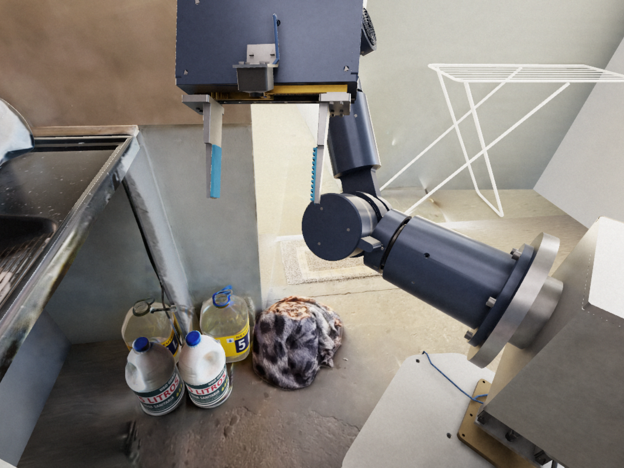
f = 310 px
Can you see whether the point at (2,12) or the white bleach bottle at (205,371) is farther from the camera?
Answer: the white bleach bottle at (205,371)
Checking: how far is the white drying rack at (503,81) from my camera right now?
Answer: 1.647 metres
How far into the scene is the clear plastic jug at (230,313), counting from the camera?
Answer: 1.104 metres
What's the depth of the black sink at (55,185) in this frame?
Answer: 0.590 metres
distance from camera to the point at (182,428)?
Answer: 1.075 metres
